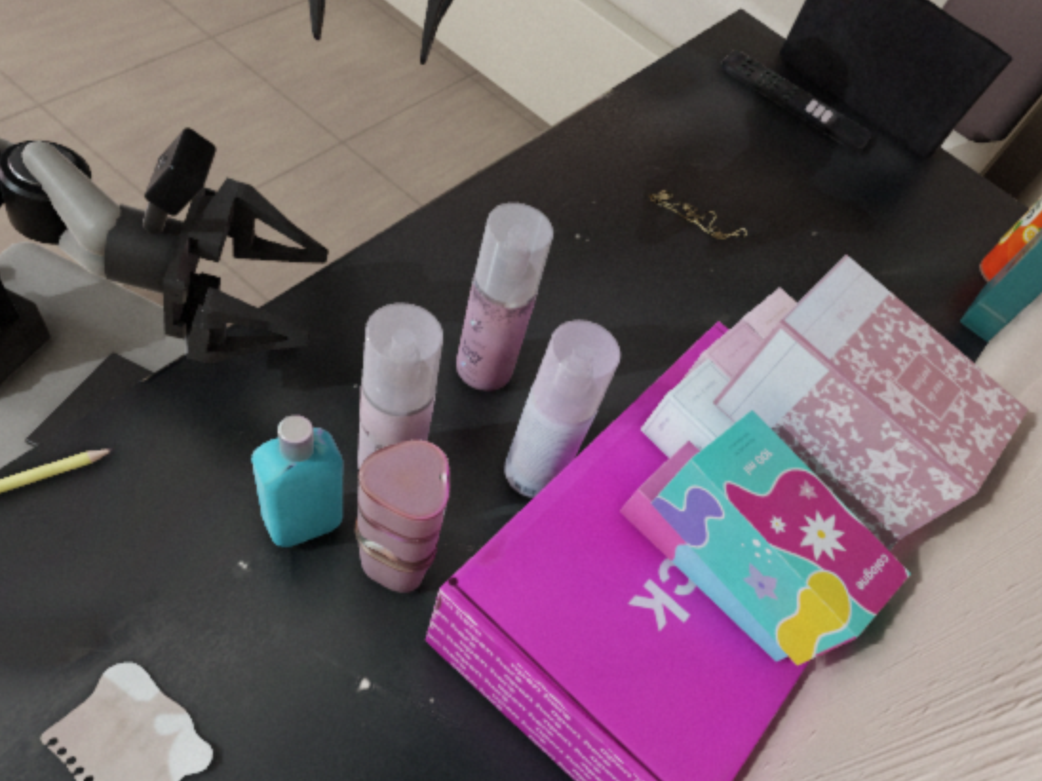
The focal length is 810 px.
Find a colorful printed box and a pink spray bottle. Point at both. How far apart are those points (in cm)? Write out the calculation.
Colorful printed box: pixel (765, 557), depth ~ 48.1 cm
Pink spray bottle: pixel (480, 356), depth ~ 68.4 cm
Gap across the image ~ 24.3 cm
Depth gap = 68.4 - 48.1 = 20.3 cm
Total distance = sqrt(gap across the image**2 + depth gap**2) = sqrt(24.3**2 + 20.3**2) = 31.7 cm
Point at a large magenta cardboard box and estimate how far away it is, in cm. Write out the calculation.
Location: (670, 726)
Edges: (562, 470), (784, 701)
Size in pixels = sqrt((784 - 562)**2 + (701 - 470)**2) = 320 px
Real size ~ 21.7 cm
Depth = focal length * real size / size in pixels = 810 * 21.7 / 320 = 54.9 cm
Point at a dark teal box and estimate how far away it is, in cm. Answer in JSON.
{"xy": [1031, 265], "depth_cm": 84.2}
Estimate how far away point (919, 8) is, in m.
0.99
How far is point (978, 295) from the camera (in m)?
0.95
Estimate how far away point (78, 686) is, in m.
0.54
